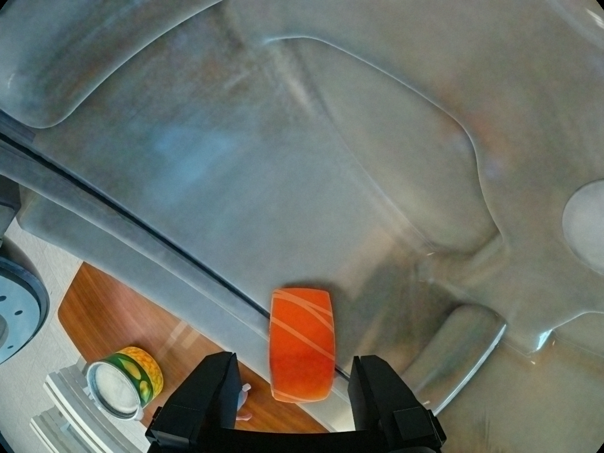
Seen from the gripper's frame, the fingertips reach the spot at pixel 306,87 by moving one centimetre to the right, twelve centimetres up and two centimetres forward.
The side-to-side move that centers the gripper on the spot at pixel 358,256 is three centimetres to the right.
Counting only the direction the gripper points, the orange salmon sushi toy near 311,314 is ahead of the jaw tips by one centimetre.
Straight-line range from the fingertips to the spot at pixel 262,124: eleven centimetres.
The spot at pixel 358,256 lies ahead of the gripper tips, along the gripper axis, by four centimetres.
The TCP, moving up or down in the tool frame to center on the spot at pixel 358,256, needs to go four centimetres up.
